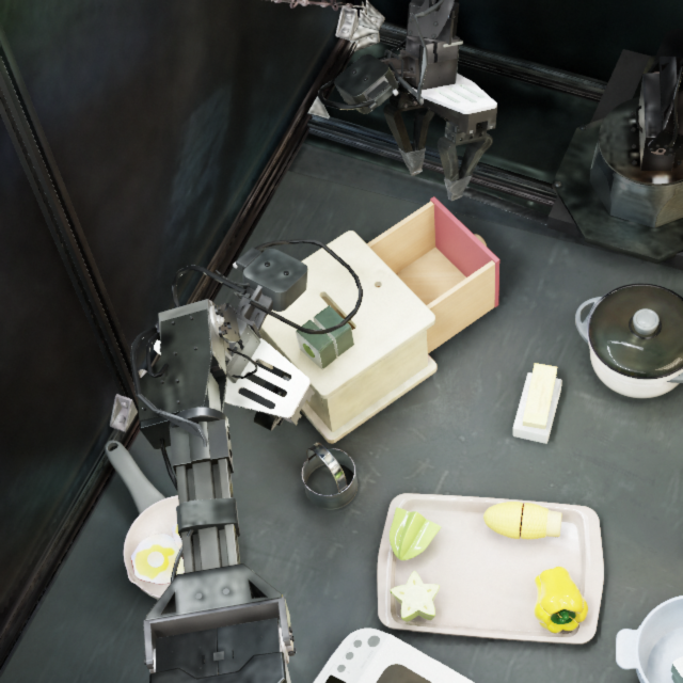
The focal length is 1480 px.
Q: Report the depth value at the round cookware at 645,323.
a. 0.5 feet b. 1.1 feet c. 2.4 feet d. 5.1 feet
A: d. 5.1 feet
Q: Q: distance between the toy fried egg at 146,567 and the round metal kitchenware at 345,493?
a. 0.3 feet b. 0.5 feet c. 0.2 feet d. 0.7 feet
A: d. 0.7 feet
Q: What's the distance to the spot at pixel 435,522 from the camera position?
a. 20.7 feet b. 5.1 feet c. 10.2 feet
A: b. 5.1 feet
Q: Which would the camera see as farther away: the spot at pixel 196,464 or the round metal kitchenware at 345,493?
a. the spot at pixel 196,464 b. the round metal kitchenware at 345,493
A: b. the round metal kitchenware at 345,493
